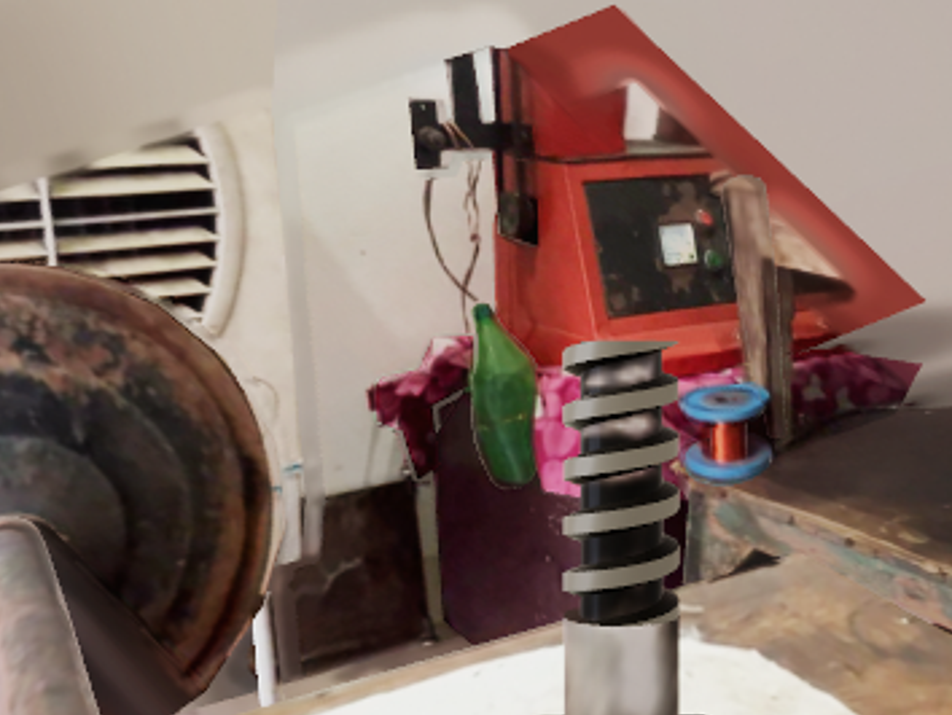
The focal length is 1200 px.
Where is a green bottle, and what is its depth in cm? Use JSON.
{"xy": [512, 455], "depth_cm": 198.5}
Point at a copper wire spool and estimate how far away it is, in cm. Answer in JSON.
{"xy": [727, 420], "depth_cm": 186.3}
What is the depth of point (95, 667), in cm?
90.8
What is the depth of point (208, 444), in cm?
95.3
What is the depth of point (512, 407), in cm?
197.4
